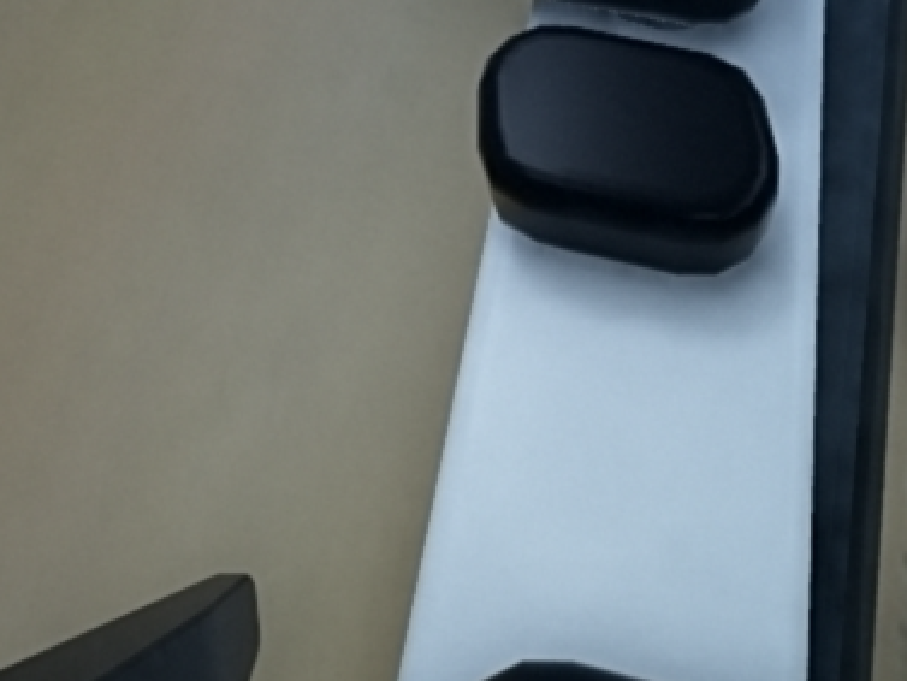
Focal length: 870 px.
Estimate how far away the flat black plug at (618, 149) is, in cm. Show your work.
Actual size: about 4.3 cm
Endpoints: (476, 120), (779, 182)
Apparent size = sqrt((779 - 476)^2 + (182 - 120)^2) = 309 px
Distance = focal length * actual size / apparent size = 870 * 4.3 / 309 = 12.1 cm
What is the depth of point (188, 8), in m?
0.201
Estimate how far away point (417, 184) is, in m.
0.179
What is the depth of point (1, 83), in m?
0.197
